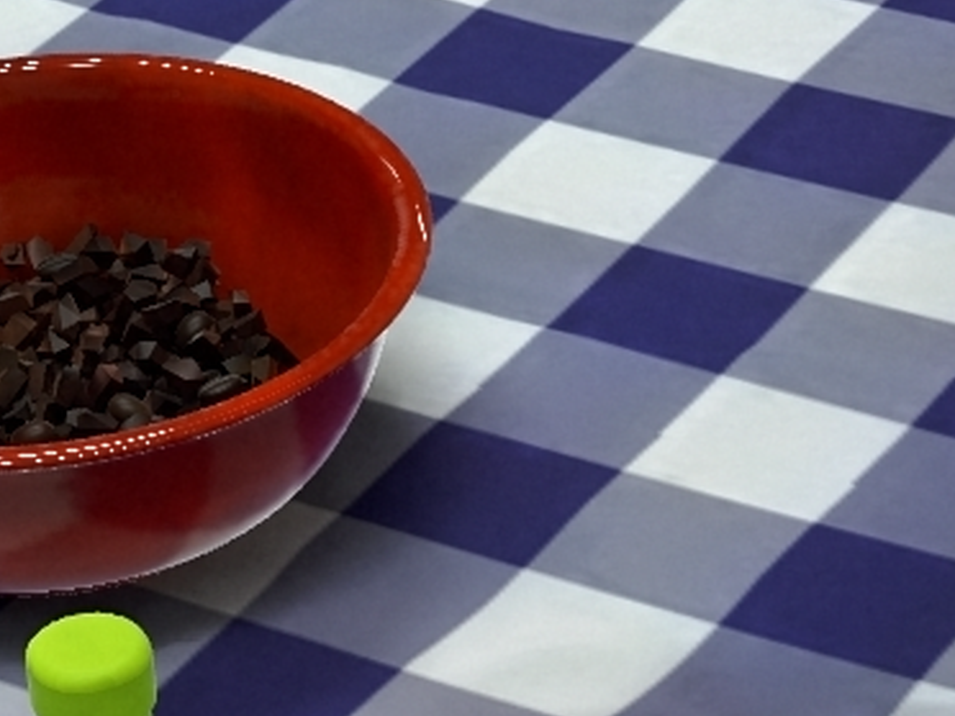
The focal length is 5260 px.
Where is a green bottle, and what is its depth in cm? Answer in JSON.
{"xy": [106, 665], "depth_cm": 83.0}
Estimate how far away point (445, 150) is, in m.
1.21
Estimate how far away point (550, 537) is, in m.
1.06
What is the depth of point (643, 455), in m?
1.08
